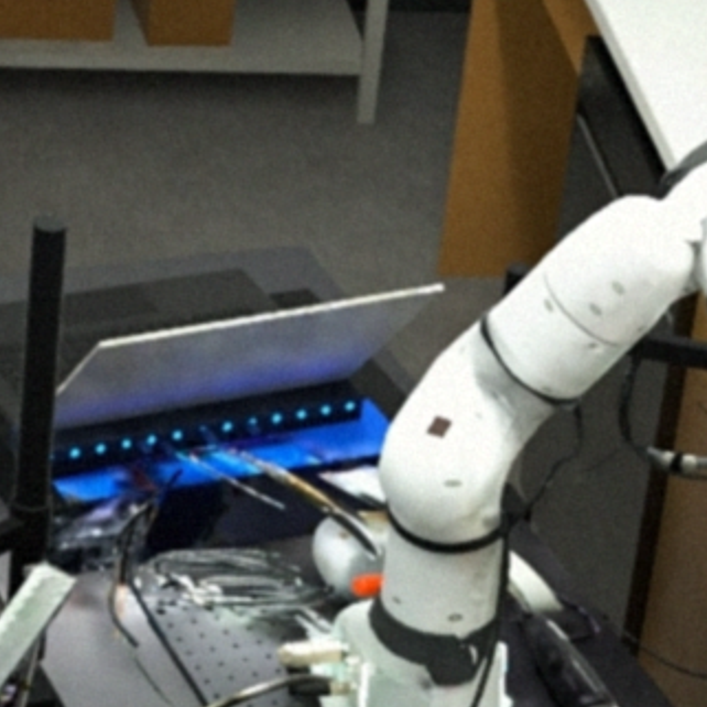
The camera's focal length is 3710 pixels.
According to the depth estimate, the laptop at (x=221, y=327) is 363 cm from the camera.
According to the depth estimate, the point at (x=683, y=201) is 326 cm from the camera.
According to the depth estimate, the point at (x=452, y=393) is 333 cm from the camera.
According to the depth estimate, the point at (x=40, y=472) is 348 cm from the camera.
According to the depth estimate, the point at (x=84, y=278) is 436 cm from the camera.
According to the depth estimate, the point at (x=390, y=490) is 330 cm from the camera.
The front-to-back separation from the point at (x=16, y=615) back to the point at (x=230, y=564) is 79 cm.
